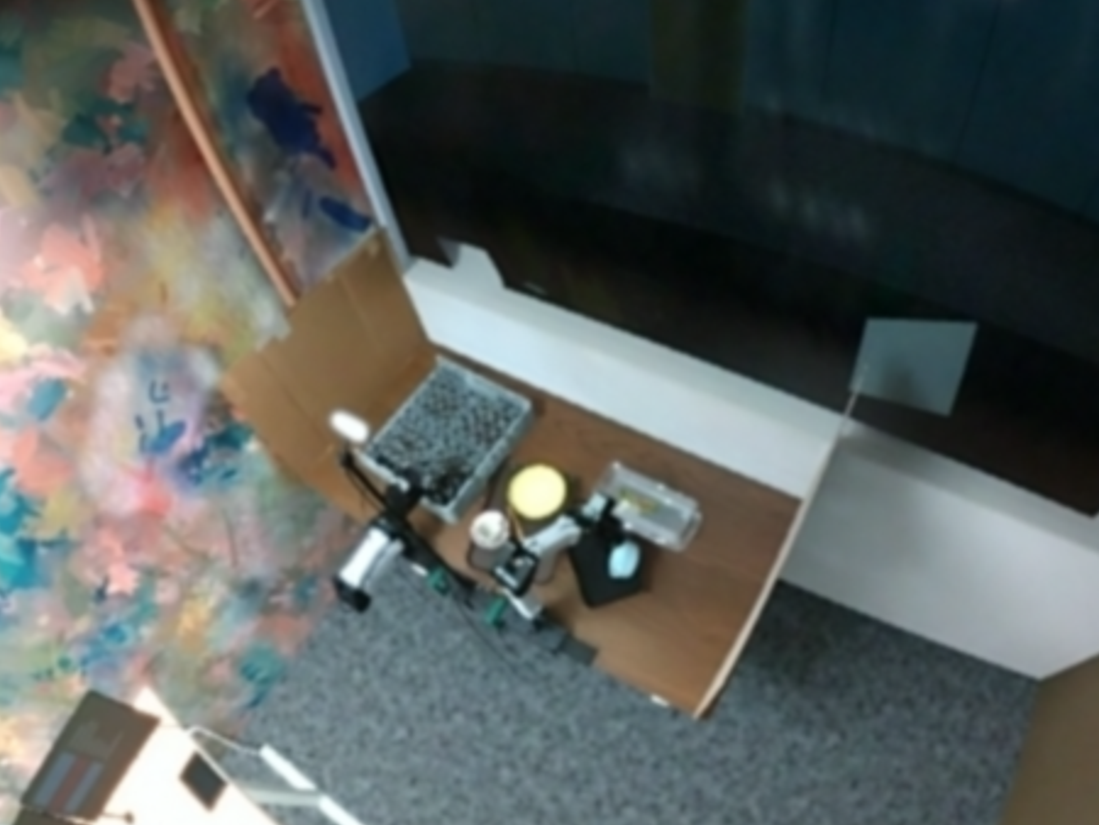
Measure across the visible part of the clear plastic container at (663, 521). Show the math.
True span ≈ 32.2 cm
Opposite edges: (598, 479), (688, 524)
Span in the image = √((688 − 598)² + (524 − 479)²) = 101 px
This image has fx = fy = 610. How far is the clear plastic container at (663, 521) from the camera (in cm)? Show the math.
Distance from the camera = focal length × true span ÷ span in the image = 610 × 32.2 ÷ 101 = 194.5 cm
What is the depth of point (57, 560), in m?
1.166
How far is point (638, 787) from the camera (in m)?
2.035
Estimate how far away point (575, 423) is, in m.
2.167
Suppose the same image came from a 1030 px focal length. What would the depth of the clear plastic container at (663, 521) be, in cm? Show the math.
Distance from the camera = focal length × true span ÷ span in the image = 1030 × 32.2 ÷ 101 = 328.4 cm
